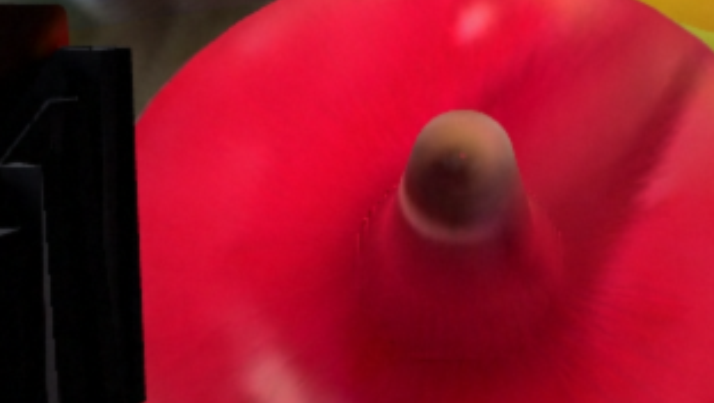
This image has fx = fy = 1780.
Estimate the camera's range to the spot at (x=438, y=301). Report lengths in mm.
=> 121
What's the distance from my viewpoint to the spot at (x=1, y=8)? Report lengths in mm.
=> 85
Which is the more faraway one, the spot at (x=275, y=175) or the spot at (x=108, y=285)?
=> spot at (x=275, y=175)
depth from camera for the spot at (x=94, y=262)
Report lengths in mm.
=> 78
Kindly provide the distance between the spot at (x=275, y=175) and the spot at (x=241, y=381). Report lengths in mm.
=> 16
What's the distance from my viewpoint to the spot at (x=241, y=381)? Report lengths in mm.
=> 132
Judging from the image, how far is the spot at (x=94, y=262) from the spot at (x=438, y=301)? Report lengths in mm.
=> 46
